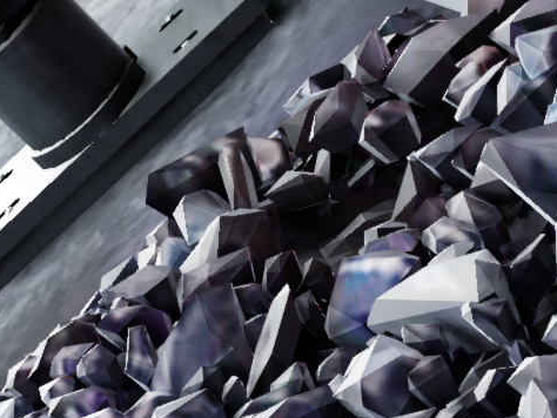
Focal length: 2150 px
The camera is separated from pixel [56, 129] by 0.955 metres.
Of pixel [346, 305] and pixel [45, 49], the one in front from the camera's view is pixel [346, 305].
From the lens, pixel [331, 272] is about 0.591 metres away.
Comparing how far pixel [382, 361] and pixel [112, 155] are from the camera, the farther is pixel [112, 155].
The segment joining pixel [331, 272] and pixel [382, 361] has a length of 0.096 metres.
The estimated distance from pixel [518, 375] to pixel [56, 129] is 0.519 metres.
